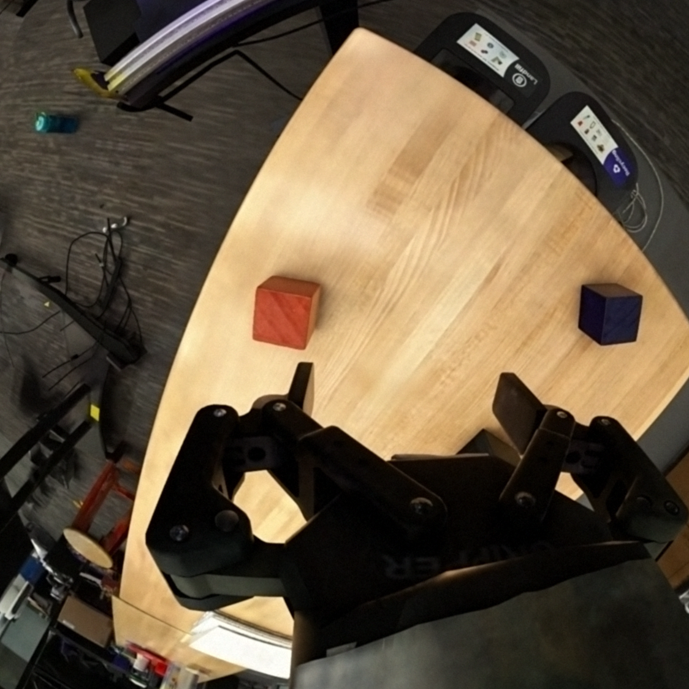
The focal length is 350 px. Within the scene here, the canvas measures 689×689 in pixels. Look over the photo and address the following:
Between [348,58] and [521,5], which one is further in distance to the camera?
[521,5]

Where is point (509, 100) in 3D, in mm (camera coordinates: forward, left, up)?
(743, -455, 684)

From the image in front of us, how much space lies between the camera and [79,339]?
1.45 meters

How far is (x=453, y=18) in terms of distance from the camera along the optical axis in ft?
1.71

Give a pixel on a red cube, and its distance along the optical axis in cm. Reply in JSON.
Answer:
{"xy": [295, 313], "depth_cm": 29.5}

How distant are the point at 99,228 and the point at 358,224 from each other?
1620 millimetres

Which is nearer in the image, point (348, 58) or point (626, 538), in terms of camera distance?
point (626, 538)

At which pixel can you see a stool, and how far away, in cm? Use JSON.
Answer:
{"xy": [100, 550], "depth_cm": 128.7}

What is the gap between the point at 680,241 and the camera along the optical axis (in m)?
1.08

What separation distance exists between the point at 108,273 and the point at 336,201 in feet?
5.21

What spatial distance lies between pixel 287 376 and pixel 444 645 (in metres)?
0.36

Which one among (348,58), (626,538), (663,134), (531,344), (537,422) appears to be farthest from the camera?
(663,134)

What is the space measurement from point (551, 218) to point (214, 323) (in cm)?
36.3

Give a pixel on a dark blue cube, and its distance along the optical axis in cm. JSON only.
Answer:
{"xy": [615, 314], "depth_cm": 26.4}

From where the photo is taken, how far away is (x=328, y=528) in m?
0.07

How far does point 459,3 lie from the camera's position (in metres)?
0.84

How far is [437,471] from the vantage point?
0.09 m

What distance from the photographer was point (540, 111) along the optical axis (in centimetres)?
98.9

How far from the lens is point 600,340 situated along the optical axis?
278 mm

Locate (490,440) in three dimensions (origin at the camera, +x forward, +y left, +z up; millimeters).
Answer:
(366, -165, -109)
